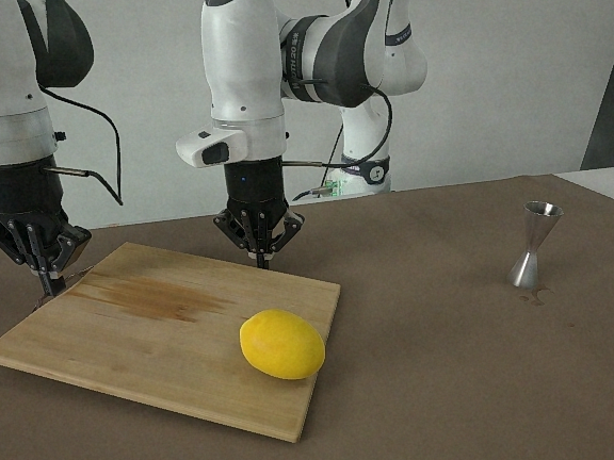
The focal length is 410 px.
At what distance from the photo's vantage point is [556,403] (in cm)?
40.2

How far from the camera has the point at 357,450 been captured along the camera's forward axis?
14.07 inches

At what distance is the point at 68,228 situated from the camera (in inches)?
18.32

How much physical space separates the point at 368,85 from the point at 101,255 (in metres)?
0.490

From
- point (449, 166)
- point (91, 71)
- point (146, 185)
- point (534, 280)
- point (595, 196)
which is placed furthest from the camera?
point (449, 166)

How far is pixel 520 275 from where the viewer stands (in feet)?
1.897

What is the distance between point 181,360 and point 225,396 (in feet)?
0.220

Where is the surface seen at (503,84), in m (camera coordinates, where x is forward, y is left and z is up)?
(1.562, -0.751, 0.556)

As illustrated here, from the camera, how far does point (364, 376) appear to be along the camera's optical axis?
0.433 metres

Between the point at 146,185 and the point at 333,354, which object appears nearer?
the point at 333,354

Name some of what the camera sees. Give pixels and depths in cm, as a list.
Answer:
- silver metal jigger (521,273): 57.7 cm
- wooden cutting board (187,308): 49.5 cm
- yellow lemon (271,337): 38.5 cm

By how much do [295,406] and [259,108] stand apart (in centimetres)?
31.4

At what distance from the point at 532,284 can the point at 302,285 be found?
0.327 metres

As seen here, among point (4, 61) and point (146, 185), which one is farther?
point (146, 185)

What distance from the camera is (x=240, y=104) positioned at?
453 mm

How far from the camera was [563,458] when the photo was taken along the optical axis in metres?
0.350

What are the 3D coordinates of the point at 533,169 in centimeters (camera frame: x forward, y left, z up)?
(179.5, -99.7, 26.5)

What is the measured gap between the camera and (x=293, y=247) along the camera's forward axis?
683 mm
